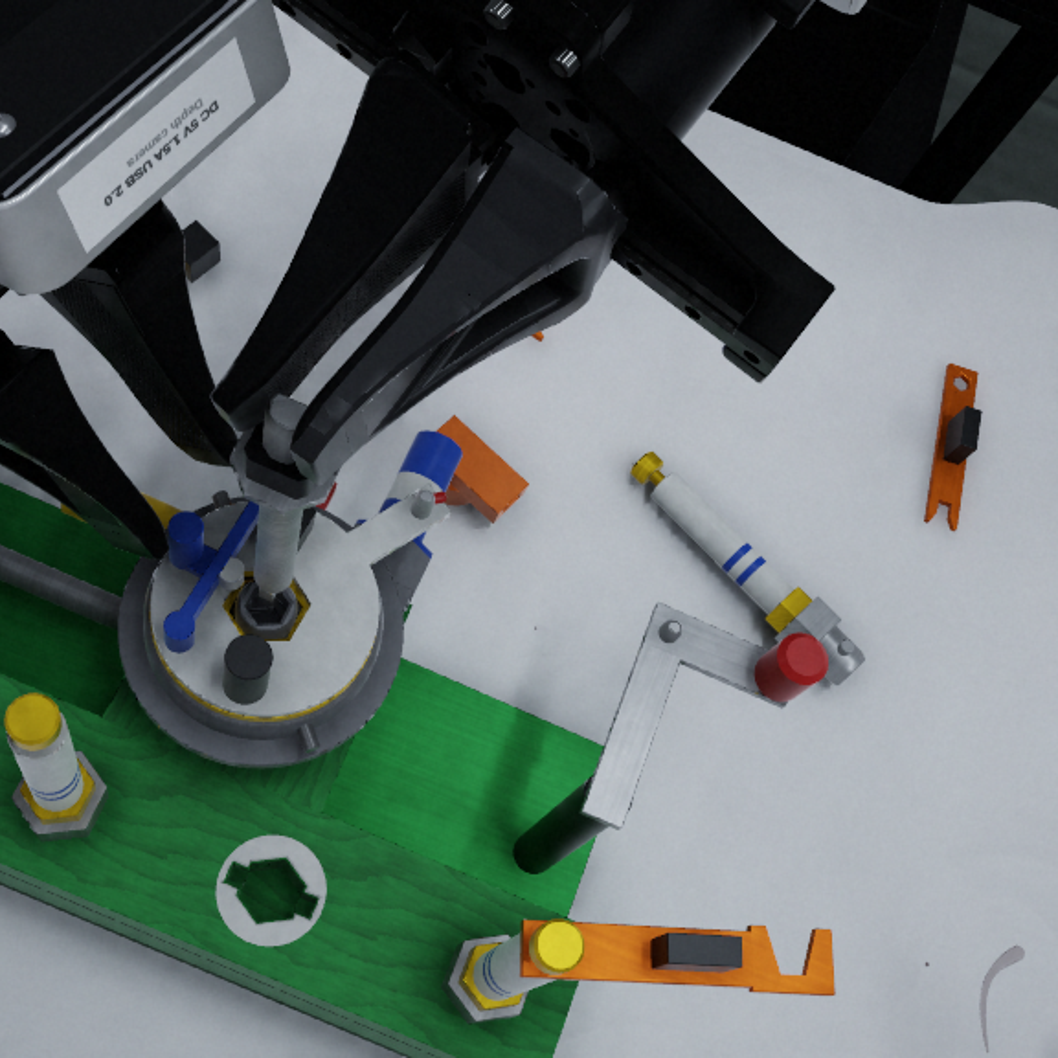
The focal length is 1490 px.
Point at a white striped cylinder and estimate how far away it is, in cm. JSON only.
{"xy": [676, 498], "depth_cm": 55.1}
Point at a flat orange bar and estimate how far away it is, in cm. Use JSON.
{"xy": [956, 416], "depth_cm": 59.3}
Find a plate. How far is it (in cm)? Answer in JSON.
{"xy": [199, 601], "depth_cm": 38.8}
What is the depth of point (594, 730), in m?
0.525
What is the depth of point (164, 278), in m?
0.348
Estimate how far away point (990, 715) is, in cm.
55.9
